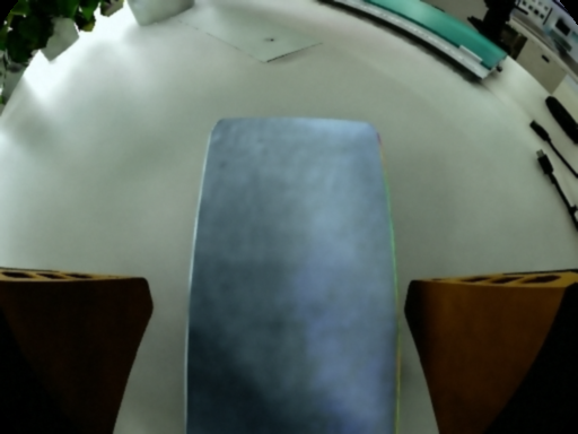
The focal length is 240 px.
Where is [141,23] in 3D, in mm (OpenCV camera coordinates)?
(-302, -397, 307)

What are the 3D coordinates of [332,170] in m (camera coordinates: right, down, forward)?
(0.014, -0.015, 0.076)

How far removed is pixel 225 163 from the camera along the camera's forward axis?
0.08m

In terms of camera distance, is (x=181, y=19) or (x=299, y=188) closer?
(x=299, y=188)

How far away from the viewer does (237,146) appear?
0.08 metres

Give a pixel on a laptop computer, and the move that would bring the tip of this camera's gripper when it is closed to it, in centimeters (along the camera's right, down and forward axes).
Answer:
(469, 48), offset (26.8, -27.4, 13.7)

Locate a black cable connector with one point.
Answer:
(546, 165)

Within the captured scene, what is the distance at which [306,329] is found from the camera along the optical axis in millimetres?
61

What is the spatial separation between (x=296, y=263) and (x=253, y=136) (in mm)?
46

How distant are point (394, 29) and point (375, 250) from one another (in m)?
0.38

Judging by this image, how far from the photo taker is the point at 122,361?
0.173ft

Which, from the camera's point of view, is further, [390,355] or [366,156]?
[366,156]

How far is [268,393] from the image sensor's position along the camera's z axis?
0.05m

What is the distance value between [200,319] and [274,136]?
64 mm

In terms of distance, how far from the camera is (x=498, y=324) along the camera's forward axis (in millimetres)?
32

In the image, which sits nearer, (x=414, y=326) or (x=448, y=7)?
(x=414, y=326)

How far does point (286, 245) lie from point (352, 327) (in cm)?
3.1

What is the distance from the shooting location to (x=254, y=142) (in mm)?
79

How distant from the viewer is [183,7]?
314 mm
